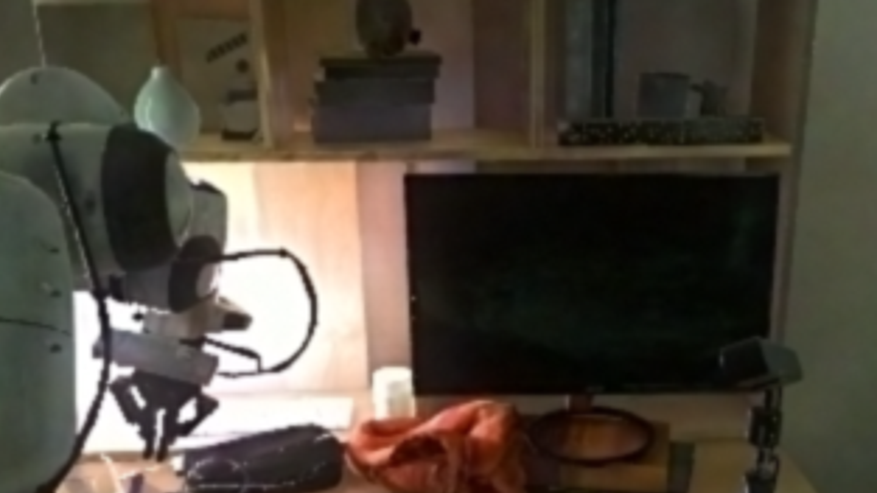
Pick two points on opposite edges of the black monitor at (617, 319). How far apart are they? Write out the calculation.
Actual size: about 52.8 cm
Opposite edges: (409, 319), (770, 319)
Size in the image = 770 - 409 = 361 px
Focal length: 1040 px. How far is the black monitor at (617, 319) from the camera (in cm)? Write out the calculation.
Distance from the camera = focal length * actual size / size in the image = 1040 * 52.8 / 361 = 152.1 cm
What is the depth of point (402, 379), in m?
1.72
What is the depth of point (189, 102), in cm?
156.4
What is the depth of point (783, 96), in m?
1.65
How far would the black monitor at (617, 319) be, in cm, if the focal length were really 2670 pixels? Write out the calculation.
Distance from the camera = focal length * actual size / size in the image = 2670 * 52.8 / 361 = 390.5 cm
